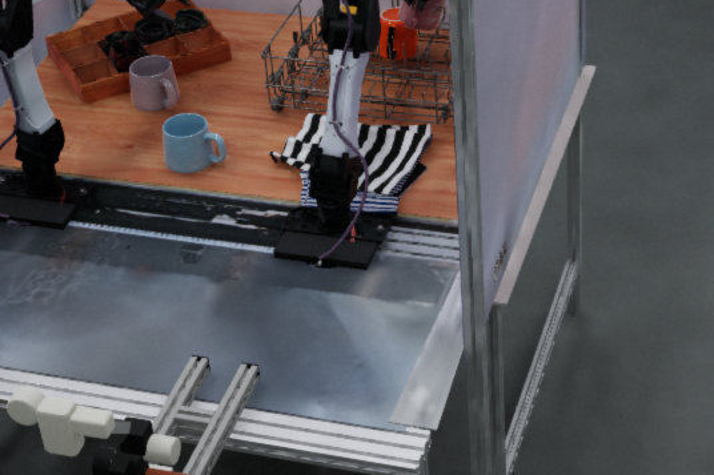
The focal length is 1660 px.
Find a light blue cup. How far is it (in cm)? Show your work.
Pixel: (187, 145)
Endpoints: (162, 143), (225, 143)
Span in pixels = 225 - 162 = 63 px
Real span ~ 12.6 cm
Distance = focal length * real span / span in pixels = 1660 * 12.6 / 63 = 332.0 cm
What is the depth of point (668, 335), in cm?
396.8
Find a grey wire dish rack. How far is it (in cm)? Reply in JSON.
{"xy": [275, 103], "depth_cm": 344.9}
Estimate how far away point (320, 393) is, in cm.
275.2
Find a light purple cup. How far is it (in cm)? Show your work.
Pixel: (147, 87)
Endpoints: (130, 87), (175, 79)
Span in pixels = sqrt((175 - 130)**2 + (87 - 79)**2) = 46 px
Real span ~ 9.6 cm
Distance = focal length * real span / span in pixels = 1660 * 9.6 / 46 = 346.4 cm
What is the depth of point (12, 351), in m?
2.895
